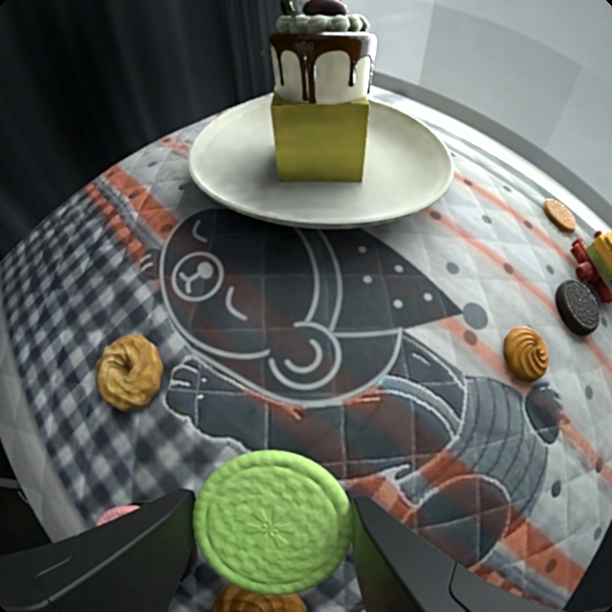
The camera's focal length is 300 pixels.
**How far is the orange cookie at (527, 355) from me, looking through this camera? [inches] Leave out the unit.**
5

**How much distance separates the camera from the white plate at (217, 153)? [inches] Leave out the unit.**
8

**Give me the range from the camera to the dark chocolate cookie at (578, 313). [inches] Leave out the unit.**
5

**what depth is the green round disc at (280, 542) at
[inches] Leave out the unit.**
2

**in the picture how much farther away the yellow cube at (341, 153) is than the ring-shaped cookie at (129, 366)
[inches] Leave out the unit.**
2

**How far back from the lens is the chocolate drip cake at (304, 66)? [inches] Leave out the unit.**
5

